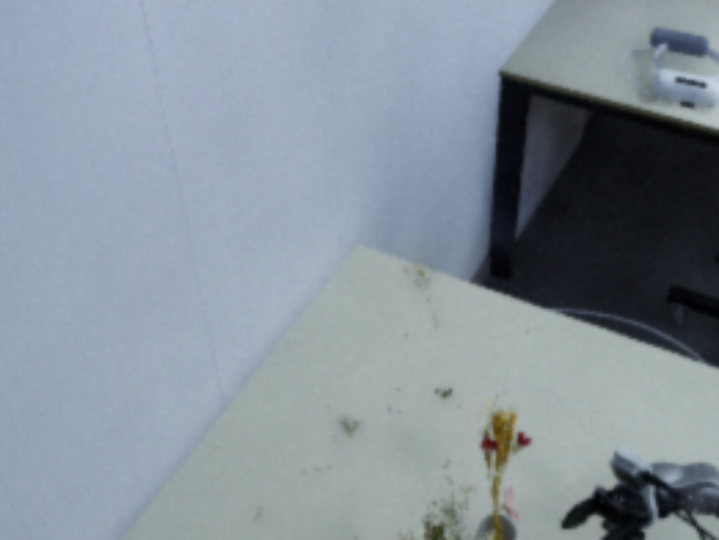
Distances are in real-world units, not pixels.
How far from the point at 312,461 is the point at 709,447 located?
2.107ft

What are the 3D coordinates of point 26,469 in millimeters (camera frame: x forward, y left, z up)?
(1197, 418, -250)

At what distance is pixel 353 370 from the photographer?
167.9 centimetres

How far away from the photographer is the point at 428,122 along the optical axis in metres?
2.063

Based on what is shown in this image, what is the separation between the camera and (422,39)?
6.202 feet

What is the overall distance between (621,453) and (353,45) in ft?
2.684

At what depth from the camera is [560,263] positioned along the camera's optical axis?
9.629 ft

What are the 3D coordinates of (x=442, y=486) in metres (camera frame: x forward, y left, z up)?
(1.500, -0.130, -0.341)

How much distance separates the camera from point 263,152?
147.2cm

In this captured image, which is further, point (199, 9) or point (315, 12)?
point (315, 12)

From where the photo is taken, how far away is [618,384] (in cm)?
163.8

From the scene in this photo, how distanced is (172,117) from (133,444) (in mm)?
495

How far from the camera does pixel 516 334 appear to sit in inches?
68.06

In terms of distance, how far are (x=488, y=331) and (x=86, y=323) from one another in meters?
0.784

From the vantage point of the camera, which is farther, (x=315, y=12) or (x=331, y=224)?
(x=331, y=224)

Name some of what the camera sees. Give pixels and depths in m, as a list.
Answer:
- yellow flower bouquet [502, 420]: 1.223 m

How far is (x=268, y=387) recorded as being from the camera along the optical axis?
1.657 meters

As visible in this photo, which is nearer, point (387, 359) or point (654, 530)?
point (654, 530)
